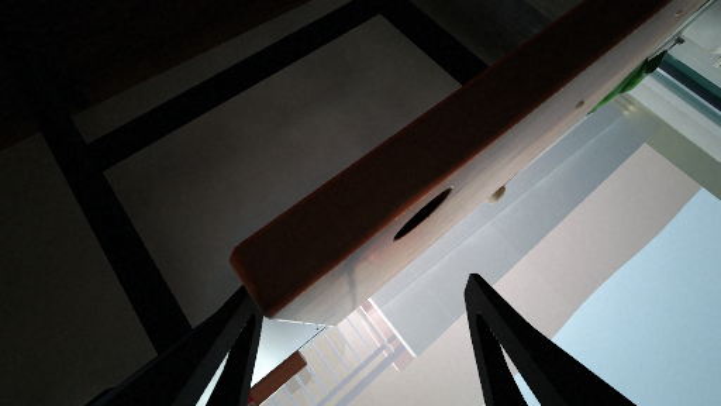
the wooden cutting board seen at <427, 167> z distance from camera (mm) = 99
pixel <228, 6> depth estimate (mm) = 745
distant one of pixel <280, 382>, pixel <325, 220> = pixel <280, 382>
pixel <349, 247> camera range (mm) = 90
pixel <359, 230> camera depth (mm) = 92
